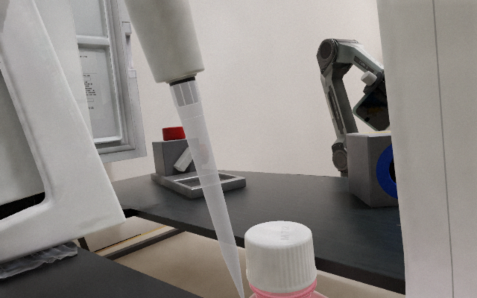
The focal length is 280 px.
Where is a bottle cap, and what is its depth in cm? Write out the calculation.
Pixel: (276, 259)
Opposite edges: (246, 258), (313, 255)
Apparent size = sqrt((313 - 246)^2 + (258 - 255)^2) = 67 px
Actual size ≈ 3.7 cm
Depth = focal length * actual size / apparent size = 280 * 3.7 / 67 = 15.5 cm
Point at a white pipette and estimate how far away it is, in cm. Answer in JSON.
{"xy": [177, 31], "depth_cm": 15.2}
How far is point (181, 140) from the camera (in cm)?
50.0
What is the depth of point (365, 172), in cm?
27.2
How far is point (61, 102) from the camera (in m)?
0.23
